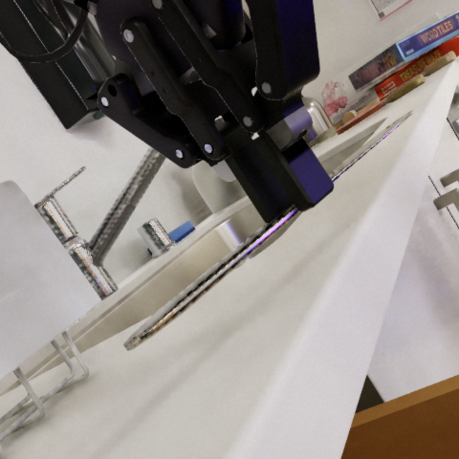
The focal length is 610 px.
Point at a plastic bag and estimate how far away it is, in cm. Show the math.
Position in the image: (333, 95)
Endpoints: (330, 80), (337, 113)
Span in the image = √((337 - 330)² + (113 - 80)²) = 34 px
True span ≈ 10.9 cm
Depth = focal length · true span / span in the image = 610 · 10.9 / 34 = 195.6 cm
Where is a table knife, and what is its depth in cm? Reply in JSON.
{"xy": [185, 297], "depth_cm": 21.1}
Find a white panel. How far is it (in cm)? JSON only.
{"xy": [59, 289], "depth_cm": 37.9}
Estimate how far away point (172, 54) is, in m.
0.26
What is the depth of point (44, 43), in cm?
112.8
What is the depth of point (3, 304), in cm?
33.9
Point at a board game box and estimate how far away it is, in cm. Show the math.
Position in the image: (404, 54)
Endpoints: (406, 36), (418, 57)
Span in the image = √((418 - 406)² + (57 - 36)²) = 24 px
True span ≈ 6.6 cm
Depth = focal length · true span / span in the image = 610 · 6.6 / 24 = 167.8 cm
